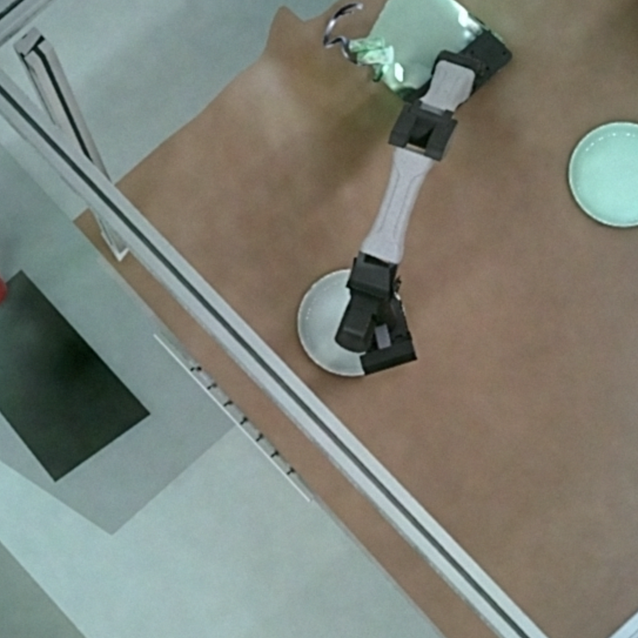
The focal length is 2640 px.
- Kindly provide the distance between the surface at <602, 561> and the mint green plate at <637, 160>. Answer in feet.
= 2
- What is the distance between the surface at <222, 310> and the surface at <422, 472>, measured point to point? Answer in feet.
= 4
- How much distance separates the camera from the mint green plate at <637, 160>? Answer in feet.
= 15
